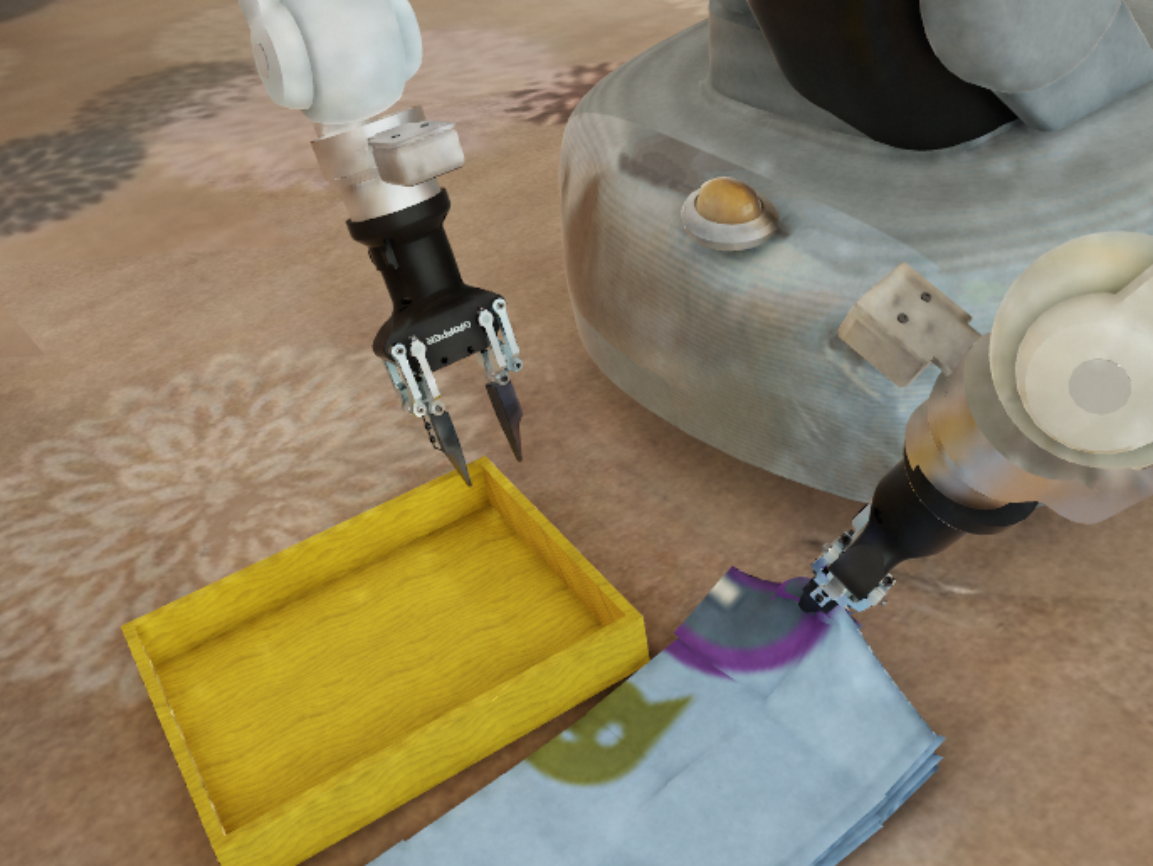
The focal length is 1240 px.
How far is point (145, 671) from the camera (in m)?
0.81
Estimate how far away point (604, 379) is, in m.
1.10
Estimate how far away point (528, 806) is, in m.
0.73
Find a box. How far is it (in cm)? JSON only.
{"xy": [252, 661], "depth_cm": 86.3}
